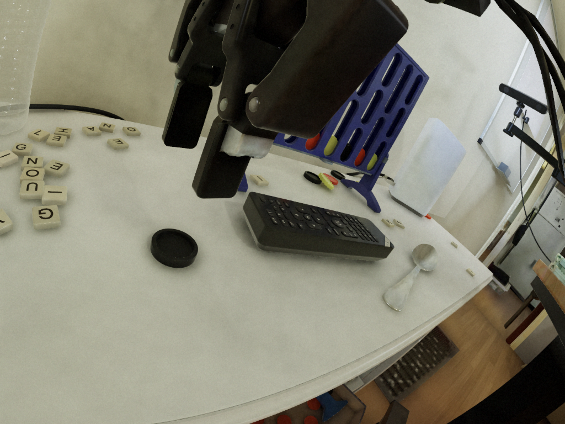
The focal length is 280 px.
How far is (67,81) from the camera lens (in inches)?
11.48

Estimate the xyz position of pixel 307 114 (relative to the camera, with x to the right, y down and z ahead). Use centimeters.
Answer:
(0.8, -3.2, 8.7)

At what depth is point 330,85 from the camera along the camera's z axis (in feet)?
0.261

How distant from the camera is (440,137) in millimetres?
521

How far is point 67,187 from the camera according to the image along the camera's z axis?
0.160 metres

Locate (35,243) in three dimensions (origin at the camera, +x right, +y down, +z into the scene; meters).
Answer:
(-0.142, 0.018, 0.115)

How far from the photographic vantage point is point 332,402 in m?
0.532

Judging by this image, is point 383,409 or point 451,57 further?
point 383,409

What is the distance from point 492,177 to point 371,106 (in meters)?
1.286

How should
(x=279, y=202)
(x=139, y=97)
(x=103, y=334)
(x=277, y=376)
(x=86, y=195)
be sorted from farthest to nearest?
(x=139, y=97) → (x=279, y=202) → (x=86, y=195) → (x=277, y=376) → (x=103, y=334)

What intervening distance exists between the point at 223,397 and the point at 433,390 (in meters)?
1.320

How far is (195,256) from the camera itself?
0.170 metres

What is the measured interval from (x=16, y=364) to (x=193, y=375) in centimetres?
8.2

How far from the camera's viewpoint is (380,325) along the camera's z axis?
20.0 centimetres

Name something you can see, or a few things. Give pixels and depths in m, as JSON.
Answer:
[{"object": "white router", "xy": [408, 187], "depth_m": 0.580}, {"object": "black remote control", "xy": [328, 227], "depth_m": 0.248}, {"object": "spoon", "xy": [428, 252], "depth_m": 0.366}, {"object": "black disc", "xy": [166, 249], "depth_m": 0.165}]

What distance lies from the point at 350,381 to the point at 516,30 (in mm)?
1330

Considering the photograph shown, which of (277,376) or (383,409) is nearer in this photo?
(277,376)

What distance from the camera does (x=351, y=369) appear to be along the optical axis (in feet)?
0.523
